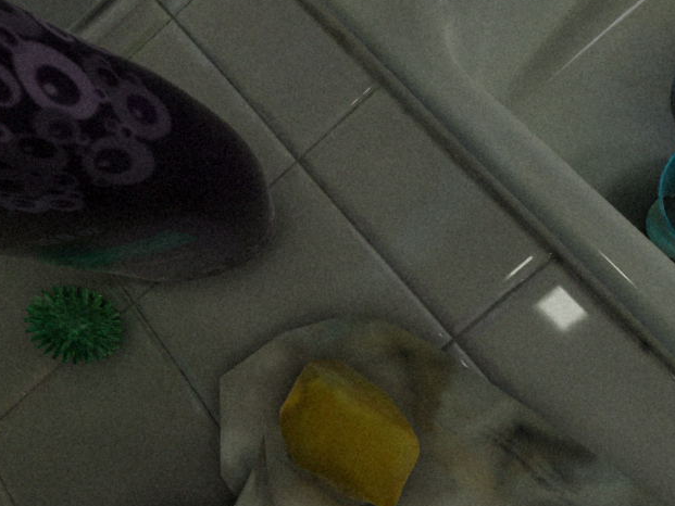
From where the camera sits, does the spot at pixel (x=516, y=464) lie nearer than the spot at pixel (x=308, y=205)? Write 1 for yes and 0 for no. 1
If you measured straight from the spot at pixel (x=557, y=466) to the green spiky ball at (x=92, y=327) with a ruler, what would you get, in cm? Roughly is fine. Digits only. 20
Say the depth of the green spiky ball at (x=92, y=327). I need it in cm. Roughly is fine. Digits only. 20
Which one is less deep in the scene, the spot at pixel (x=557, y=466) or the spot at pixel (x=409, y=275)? spot at pixel (x=557, y=466)
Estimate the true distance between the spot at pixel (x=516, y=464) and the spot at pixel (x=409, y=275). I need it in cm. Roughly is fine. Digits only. 9
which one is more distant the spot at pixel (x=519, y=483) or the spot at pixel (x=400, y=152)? spot at pixel (x=400, y=152)
